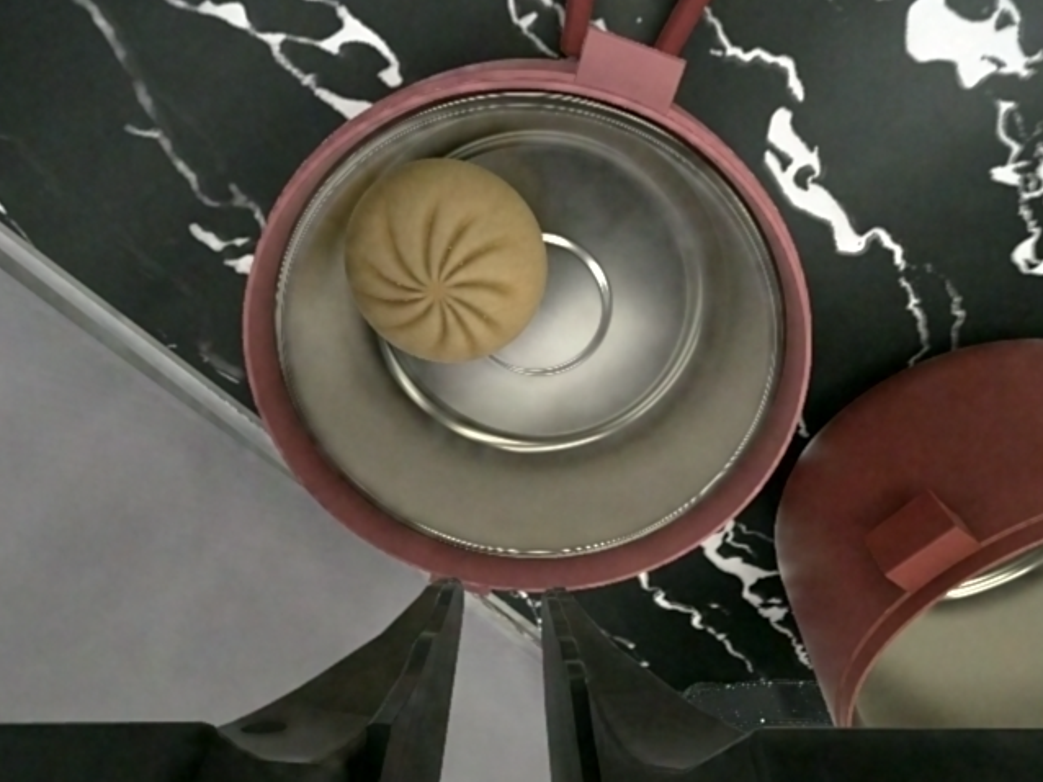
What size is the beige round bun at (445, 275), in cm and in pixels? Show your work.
Actual size: about 5.7 cm
Edges: (445, 158), (445, 363)
Size in the image = 363 - 158 = 205 px
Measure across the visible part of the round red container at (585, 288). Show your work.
Actual size: about 13.4 cm
Edges: (399, 90), (765, 480)
Size in the image = sqrt((765 - 399)^2 + (480 - 90)^2) = 535 px
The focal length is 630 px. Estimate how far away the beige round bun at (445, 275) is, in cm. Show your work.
Distance = focal length * actual size / size in the image = 630 * 5.7 / 205 = 17.5 cm
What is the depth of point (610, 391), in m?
0.230
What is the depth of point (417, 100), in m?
0.126
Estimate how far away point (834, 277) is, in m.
0.210
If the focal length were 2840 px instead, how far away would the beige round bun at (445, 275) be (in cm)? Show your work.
Distance = focal length * actual size / size in the image = 2840 * 5.7 / 205 = 79.0 cm
